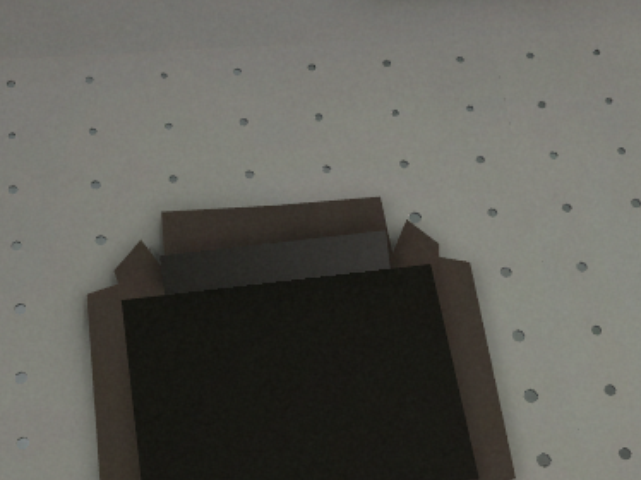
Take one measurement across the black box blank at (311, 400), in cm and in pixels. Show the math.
True size ≈ 14.8 cm
Endpoints: (96, 416), (496, 388)
Apparent size = √((496 − 96)² + (416 − 388)²) = 401 px
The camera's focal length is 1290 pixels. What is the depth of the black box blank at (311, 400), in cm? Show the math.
Depth = focal length × true size / apparent size = 1290 × 14.8 / 401 = 47.6 cm
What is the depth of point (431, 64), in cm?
54.9
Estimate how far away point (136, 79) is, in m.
0.532
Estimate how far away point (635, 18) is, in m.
0.569
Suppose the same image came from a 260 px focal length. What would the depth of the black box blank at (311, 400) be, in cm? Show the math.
Depth = focal length × true size / apparent size = 260 × 14.8 / 401 = 9.6 cm
